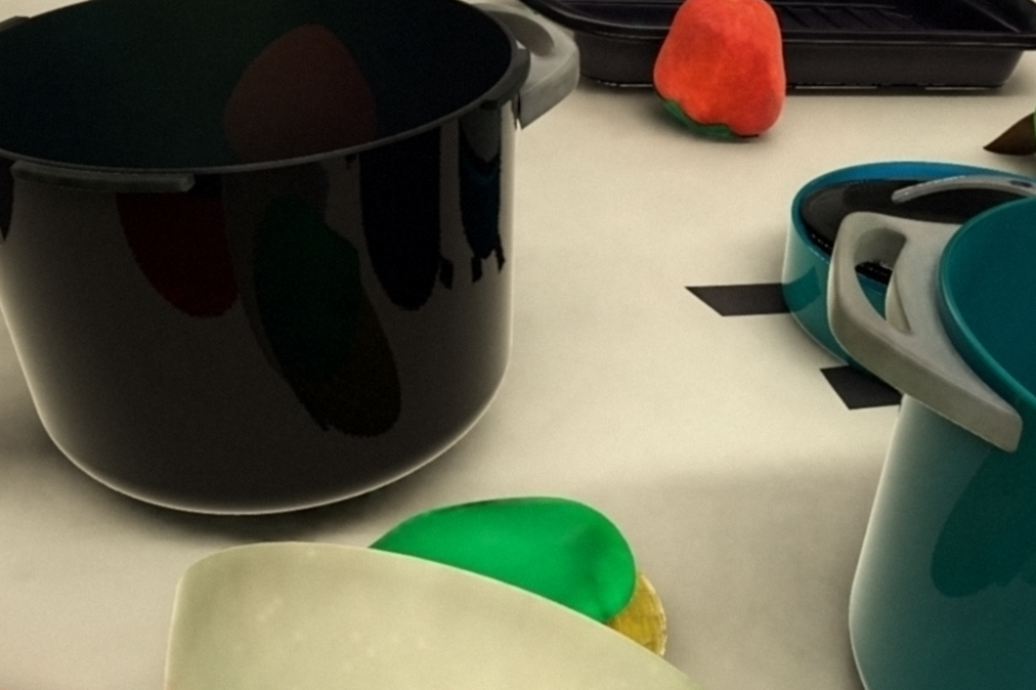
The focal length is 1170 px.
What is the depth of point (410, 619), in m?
0.13
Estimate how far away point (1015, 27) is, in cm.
54.4
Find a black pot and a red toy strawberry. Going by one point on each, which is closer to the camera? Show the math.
Black pot: at (278, 139), depth: about 30.0 cm
Red toy strawberry: at (725, 92), depth: about 43.5 cm
Compare the depths: 30.0 < 43.5
Closer to the camera: black pot
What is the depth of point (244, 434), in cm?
22.0
